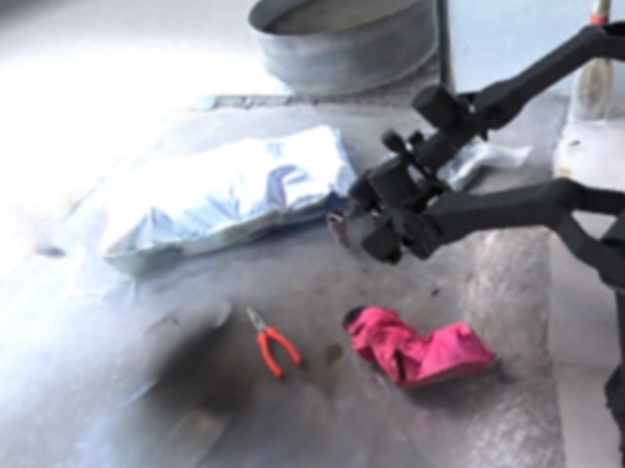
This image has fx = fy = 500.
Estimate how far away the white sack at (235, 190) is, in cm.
126.1
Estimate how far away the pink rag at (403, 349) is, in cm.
84.3
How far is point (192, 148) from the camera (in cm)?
175.3
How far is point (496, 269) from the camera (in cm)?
100.6
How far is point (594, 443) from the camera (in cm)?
70.8
